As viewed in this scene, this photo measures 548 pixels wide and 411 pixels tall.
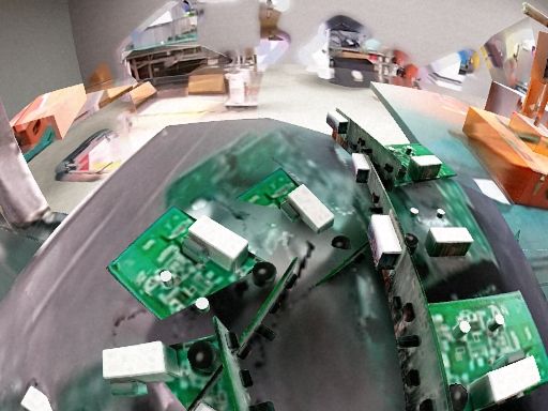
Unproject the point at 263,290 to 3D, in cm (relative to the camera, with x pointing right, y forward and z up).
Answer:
(-0.5, 12.2, -4.1)

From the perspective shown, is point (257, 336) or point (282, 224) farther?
point (282, 224)

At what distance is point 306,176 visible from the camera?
0.202 m

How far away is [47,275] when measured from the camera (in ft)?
0.388

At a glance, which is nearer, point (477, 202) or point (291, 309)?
point (291, 309)

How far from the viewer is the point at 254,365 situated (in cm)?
9.2

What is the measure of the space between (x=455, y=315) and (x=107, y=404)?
6.25 inches

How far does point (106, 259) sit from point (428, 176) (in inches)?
9.58

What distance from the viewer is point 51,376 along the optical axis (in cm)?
7.2

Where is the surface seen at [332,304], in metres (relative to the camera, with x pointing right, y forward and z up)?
(0.028, 0.115, -0.047)

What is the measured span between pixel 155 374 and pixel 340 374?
72mm

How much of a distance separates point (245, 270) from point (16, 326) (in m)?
0.149

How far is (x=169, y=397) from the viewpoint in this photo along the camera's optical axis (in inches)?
3.06

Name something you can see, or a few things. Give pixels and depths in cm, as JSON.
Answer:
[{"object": "circuit board", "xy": [277, 192], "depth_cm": 17.7}]

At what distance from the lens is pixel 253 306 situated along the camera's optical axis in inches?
4.50

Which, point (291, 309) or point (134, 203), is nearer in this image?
point (291, 309)

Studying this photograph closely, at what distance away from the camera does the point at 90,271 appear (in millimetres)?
125

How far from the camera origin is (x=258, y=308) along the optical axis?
0.113 m
